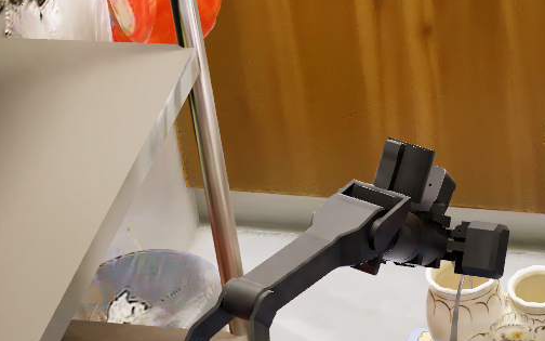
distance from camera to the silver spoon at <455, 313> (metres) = 2.56
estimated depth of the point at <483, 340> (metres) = 2.64
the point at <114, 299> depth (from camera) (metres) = 3.38
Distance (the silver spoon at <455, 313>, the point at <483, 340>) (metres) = 0.10
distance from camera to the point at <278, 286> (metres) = 2.23
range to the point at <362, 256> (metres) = 2.33
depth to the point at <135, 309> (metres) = 3.40
